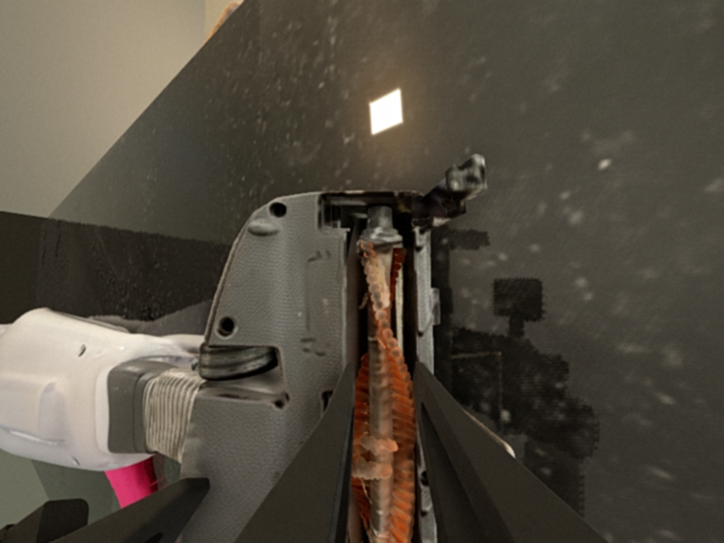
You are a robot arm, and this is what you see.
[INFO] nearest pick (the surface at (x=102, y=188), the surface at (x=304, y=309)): the surface at (x=304, y=309)
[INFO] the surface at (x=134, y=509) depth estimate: 7.6 centimetres
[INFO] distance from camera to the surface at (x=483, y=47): 12.7 centimetres
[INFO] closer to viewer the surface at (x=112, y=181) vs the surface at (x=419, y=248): the surface at (x=419, y=248)
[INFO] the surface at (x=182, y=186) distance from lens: 30.2 centimetres
